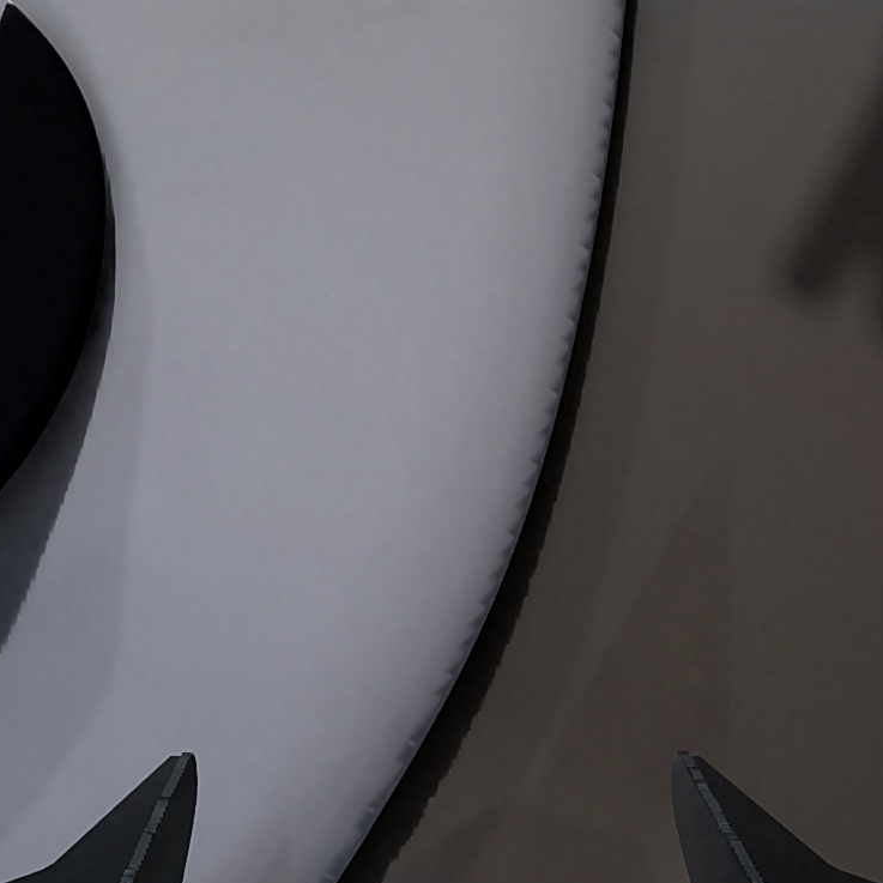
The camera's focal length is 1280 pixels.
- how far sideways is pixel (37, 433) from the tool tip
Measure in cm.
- Left 7.8 cm.
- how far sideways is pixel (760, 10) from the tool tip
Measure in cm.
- Right 7.8 cm.
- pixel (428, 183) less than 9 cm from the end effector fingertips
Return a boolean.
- False
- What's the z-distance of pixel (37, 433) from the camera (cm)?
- 25.9 cm.
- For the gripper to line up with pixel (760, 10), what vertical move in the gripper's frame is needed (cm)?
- Up 8.2 cm.
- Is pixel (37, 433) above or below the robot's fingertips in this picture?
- Above.
